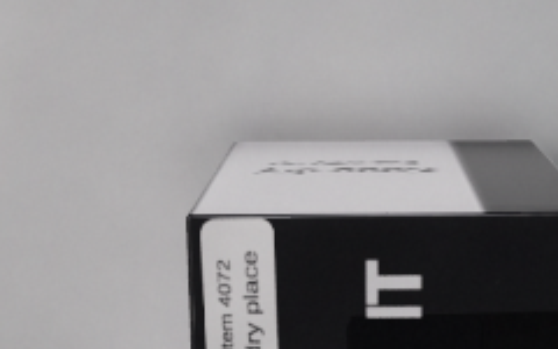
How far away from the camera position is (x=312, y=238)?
13.5 centimetres

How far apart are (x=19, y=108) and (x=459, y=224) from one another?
0.08 metres

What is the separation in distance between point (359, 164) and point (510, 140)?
3.2cm

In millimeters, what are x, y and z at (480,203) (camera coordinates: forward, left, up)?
(138, -23, -3)

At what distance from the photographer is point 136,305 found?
0.637 ft

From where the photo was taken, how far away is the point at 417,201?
140 mm

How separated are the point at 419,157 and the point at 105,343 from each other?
62mm

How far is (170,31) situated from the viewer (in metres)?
0.19

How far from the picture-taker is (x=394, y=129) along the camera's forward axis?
18.6 cm

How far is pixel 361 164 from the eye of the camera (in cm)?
16.5

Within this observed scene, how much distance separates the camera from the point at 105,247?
193 millimetres

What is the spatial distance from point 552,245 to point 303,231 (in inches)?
1.11

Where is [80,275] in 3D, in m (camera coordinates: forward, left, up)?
(0.194, 0.031, -0.016)

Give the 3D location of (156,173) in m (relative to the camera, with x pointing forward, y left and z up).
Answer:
(0.190, 0.019, 0.000)

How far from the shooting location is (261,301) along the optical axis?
5.39 inches

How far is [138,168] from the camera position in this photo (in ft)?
0.62
